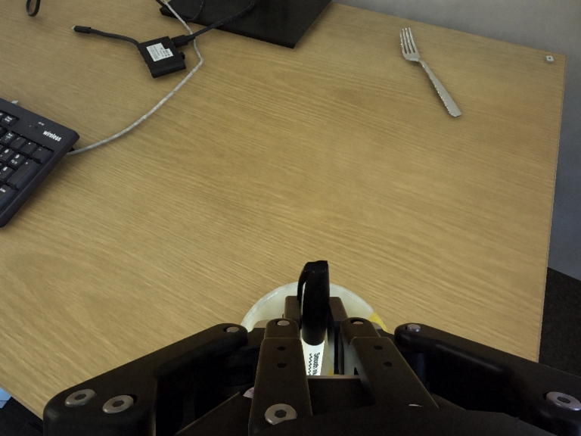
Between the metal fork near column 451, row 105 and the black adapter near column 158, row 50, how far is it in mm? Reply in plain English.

The distance is about 456 millimeters.

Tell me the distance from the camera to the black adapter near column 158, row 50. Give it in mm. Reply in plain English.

It's roughly 513 millimeters from the lens.

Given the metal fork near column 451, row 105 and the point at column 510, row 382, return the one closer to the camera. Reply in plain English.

The point at column 510, row 382, I think.

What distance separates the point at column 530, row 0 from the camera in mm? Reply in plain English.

I'd say 519 millimeters.

